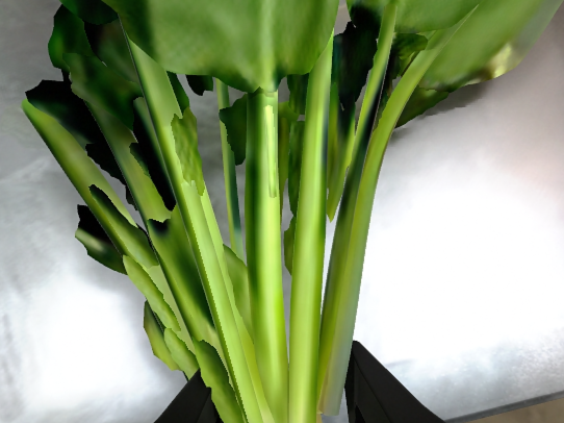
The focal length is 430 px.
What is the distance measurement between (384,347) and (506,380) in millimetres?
37

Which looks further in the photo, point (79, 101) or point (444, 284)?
point (444, 284)

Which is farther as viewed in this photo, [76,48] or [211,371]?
[76,48]

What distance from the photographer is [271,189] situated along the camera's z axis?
0.255 ft

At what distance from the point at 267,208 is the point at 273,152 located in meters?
0.011

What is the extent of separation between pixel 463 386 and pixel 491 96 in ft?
0.353

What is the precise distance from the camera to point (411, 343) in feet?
0.455

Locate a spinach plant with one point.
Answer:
[488,10]

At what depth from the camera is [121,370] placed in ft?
0.442

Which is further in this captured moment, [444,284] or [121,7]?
[444,284]

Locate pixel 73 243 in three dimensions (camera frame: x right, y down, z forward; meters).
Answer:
(-0.072, 0.011, 0.147)

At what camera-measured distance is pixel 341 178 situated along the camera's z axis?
0.101m

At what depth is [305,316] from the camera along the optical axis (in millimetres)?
84

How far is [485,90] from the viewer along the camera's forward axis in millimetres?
168

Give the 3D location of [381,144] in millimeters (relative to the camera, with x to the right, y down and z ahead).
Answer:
(26, -18, 111)

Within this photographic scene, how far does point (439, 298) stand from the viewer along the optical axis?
0.470ft

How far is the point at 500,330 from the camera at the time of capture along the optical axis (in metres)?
0.140

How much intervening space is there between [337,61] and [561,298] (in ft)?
0.365
